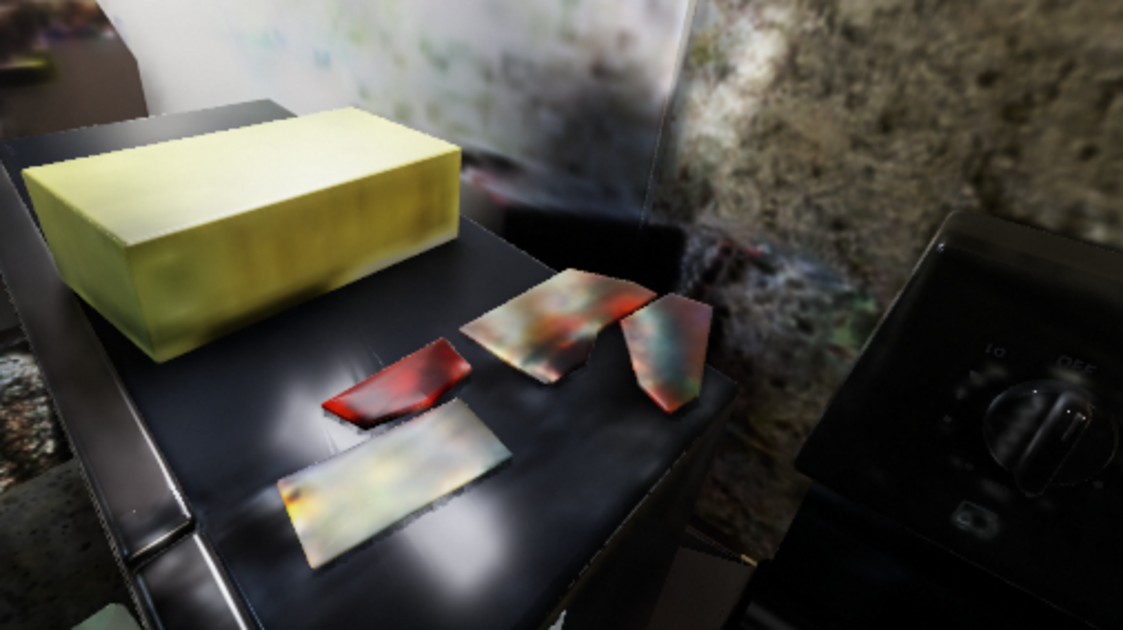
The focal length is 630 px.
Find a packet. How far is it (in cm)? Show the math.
Position in the image: (365, 498)
Edges: (295, 526), (487, 430)
Size in pixels = sqrt((487 - 295)^2 + (526 - 430)^2) = 215 px
True size: about 7.3 cm
Distance = focal length * true size / size in pixels = 630 * 7.3 / 215 = 21.4 cm
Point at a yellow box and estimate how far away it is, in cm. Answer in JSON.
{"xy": [214, 211], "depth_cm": 24.6}
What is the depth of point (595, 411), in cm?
25.3
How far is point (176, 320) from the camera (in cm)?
24.7
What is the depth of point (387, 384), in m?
0.25
